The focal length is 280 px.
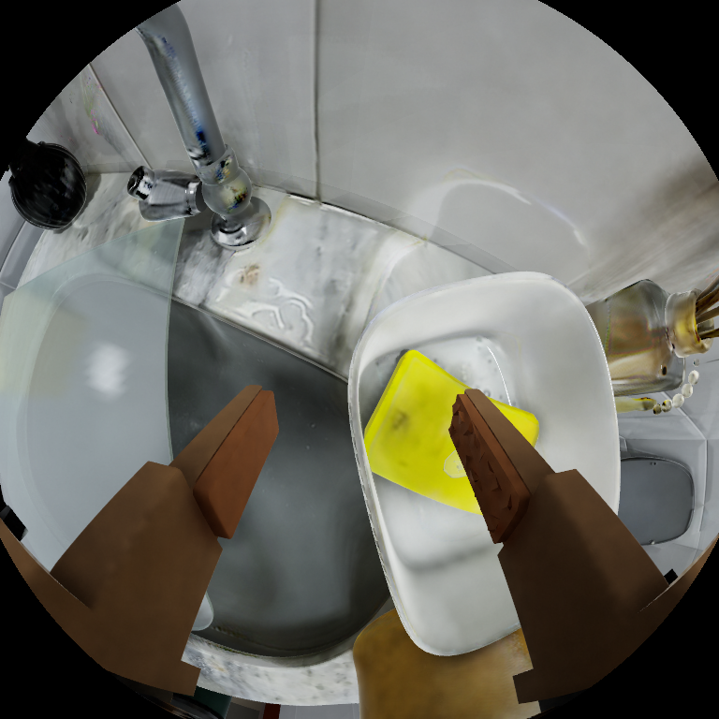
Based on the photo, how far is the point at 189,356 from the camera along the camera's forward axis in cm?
29.9

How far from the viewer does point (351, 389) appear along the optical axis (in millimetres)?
92

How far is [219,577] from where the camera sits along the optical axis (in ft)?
0.77

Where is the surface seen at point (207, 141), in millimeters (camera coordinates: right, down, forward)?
(-82, -117, 100)

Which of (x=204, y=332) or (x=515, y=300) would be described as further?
(x=204, y=332)

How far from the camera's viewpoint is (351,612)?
18.7cm

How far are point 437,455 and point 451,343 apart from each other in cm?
7.8

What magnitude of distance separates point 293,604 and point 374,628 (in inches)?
6.24

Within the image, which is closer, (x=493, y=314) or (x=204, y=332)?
(x=493, y=314)

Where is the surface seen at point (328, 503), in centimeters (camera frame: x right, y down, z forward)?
(-3.6, 16.6, 28.8)

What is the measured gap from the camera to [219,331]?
0.25 metres

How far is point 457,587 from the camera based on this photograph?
5.04 inches

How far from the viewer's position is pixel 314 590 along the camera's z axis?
0.23m

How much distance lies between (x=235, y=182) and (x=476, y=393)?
17.7 cm

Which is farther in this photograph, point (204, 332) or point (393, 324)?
point (204, 332)

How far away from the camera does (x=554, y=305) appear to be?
0.402ft

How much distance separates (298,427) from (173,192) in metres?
0.26
